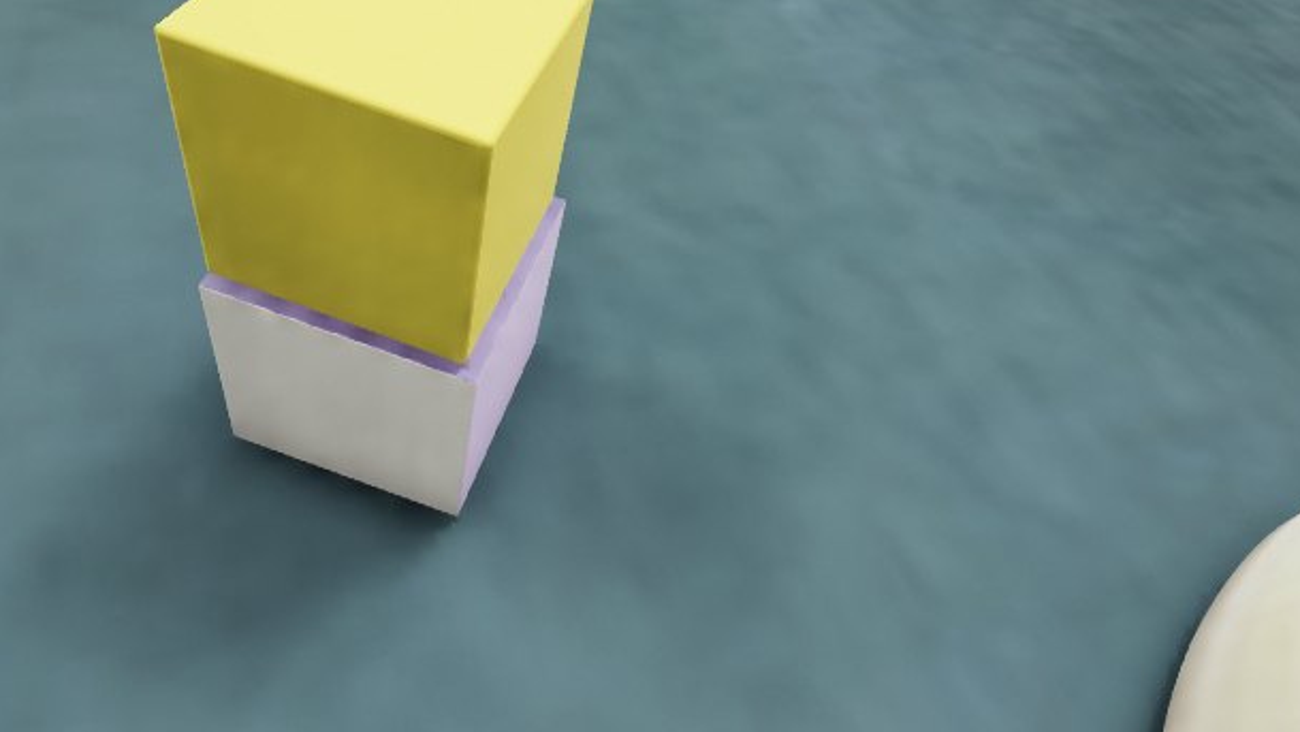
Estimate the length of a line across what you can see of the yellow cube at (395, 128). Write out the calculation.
Actual size: about 4.8 cm
Opposite edges: (158, 49), (554, 182)
Apparent size = sqrt((554 - 158)^2 + (182 - 49)^2) = 418 px
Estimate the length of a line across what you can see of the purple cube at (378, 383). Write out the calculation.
Actual size: about 4.6 cm
Opposite edges: (230, 417), (531, 350)
Apparent size = sqrt((531 - 230)^2 + (417 - 350)^2) = 308 px
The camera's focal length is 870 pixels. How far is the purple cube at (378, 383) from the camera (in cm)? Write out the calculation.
Depth = focal length * actual size / apparent size = 870 * 4.6 / 308 = 13.0 cm
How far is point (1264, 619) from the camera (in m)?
0.12
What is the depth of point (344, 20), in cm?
8.8
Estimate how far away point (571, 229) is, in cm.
17.6
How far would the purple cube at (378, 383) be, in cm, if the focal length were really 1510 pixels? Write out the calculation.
Depth = focal length * actual size / apparent size = 1510 * 4.6 / 308 = 22.6 cm
